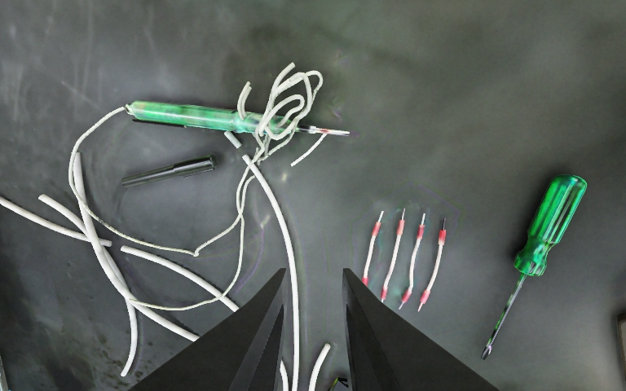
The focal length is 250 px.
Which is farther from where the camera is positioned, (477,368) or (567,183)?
(477,368)

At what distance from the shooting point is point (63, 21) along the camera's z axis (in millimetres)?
170

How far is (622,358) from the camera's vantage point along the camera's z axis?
178mm

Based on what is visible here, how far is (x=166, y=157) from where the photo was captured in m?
0.19

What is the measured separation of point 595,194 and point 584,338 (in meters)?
0.11

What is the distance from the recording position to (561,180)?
149 millimetres

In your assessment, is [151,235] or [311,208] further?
[151,235]

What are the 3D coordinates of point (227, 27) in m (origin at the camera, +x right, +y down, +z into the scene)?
(-0.055, -0.107, 0.159)

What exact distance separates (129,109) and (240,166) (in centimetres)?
8.2

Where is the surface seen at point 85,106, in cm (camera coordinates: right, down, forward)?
(-16.8, -6.6, 18.4)

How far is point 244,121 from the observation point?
6.28 inches

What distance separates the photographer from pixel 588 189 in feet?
0.52

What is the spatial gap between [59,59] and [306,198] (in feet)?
0.66

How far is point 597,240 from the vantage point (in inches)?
6.52

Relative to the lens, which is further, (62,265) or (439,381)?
(62,265)

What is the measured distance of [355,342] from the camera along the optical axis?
91mm

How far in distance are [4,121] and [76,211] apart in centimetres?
8.4

